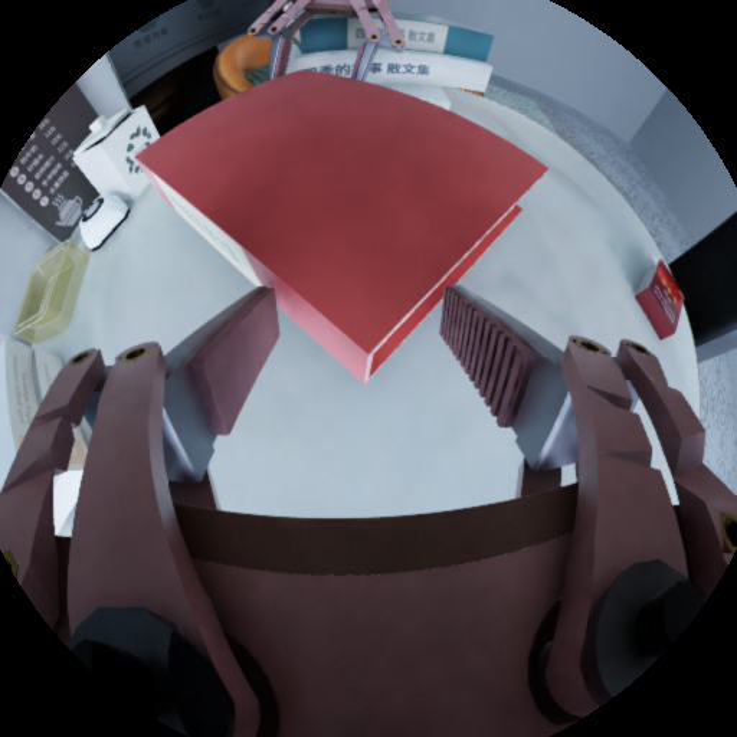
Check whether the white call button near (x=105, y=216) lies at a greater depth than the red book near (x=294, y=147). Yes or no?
yes
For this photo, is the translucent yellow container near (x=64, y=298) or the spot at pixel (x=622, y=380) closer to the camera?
the spot at pixel (x=622, y=380)
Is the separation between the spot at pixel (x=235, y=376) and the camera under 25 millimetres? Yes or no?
no
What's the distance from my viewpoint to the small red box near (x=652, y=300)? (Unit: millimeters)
164 millimetres
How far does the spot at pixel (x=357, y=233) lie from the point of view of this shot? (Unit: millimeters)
86 millimetres
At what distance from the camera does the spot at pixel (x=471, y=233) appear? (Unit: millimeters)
89 millimetres
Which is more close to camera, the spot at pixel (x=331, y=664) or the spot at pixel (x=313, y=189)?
the spot at pixel (x=331, y=664)
